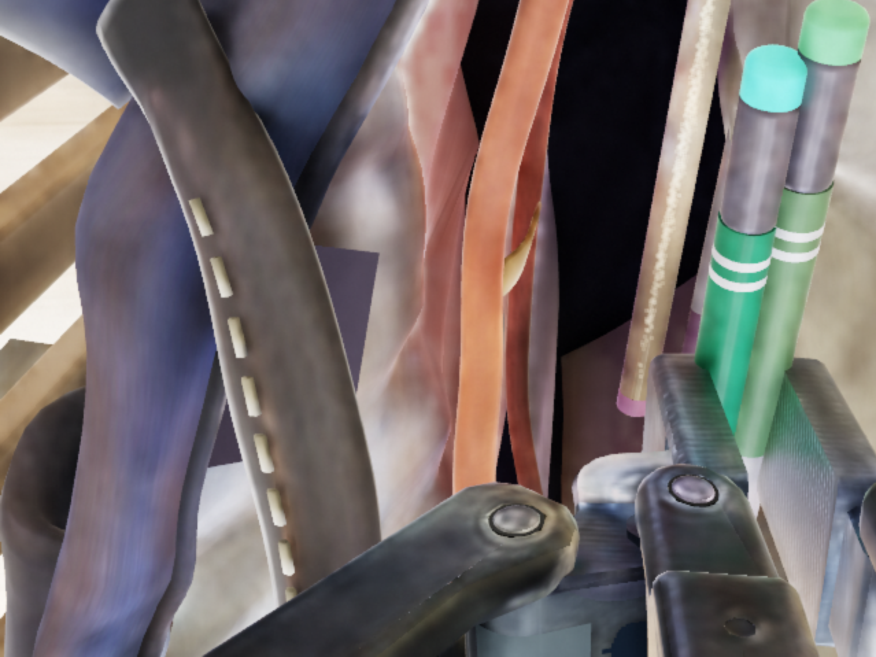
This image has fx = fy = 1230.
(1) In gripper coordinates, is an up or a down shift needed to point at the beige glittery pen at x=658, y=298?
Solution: down
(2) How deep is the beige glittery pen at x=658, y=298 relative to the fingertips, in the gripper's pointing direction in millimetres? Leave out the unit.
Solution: 147
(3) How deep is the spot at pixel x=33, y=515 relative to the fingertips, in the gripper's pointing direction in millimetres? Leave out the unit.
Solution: 33
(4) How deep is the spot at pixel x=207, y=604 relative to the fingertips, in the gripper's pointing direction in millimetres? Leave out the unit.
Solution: 50
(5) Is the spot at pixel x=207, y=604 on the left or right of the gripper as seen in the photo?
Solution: left
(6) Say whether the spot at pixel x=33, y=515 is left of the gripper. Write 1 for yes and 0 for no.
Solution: 1
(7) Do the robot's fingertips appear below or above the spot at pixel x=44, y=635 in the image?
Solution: above
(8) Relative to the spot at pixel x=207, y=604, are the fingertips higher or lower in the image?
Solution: higher
